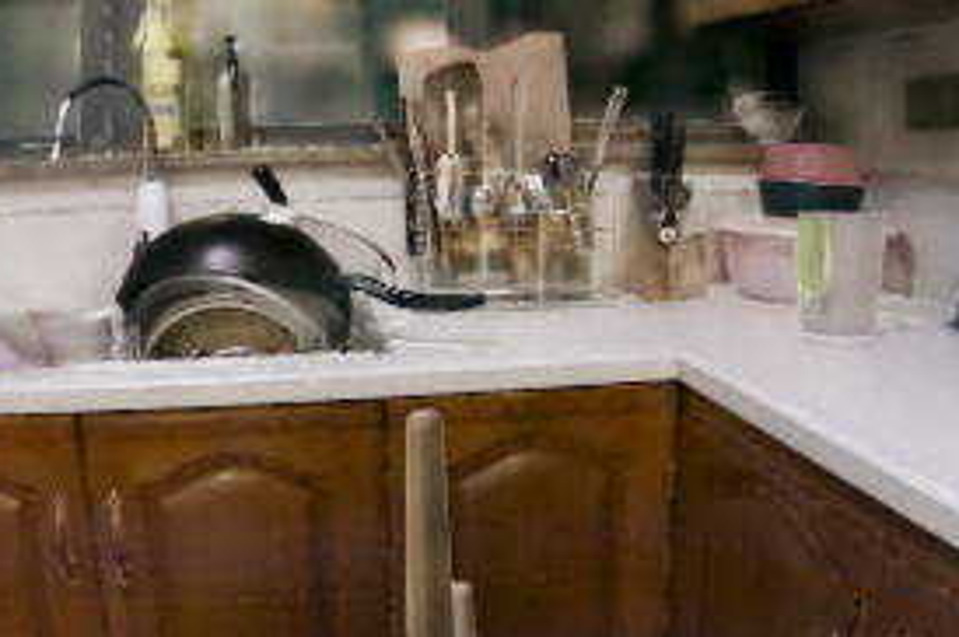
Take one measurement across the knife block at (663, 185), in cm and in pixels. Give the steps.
Actual size ≈ 30.3 cm
Edge pixels: (663, 112), (663, 300)
Size in pixels = 300 - 112 = 188 px
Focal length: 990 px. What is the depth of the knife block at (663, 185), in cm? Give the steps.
Depth = focal length * actual size / size in pixels = 990 * 30.3 / 188 = 159.6 cm
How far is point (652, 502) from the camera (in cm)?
124.0
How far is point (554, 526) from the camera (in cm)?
121.5
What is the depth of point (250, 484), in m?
1.121
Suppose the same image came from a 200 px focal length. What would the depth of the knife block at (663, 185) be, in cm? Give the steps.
Depth = focal length * actual size / size in pixels = 200 * 30.3 / 188 = 32.2 cm
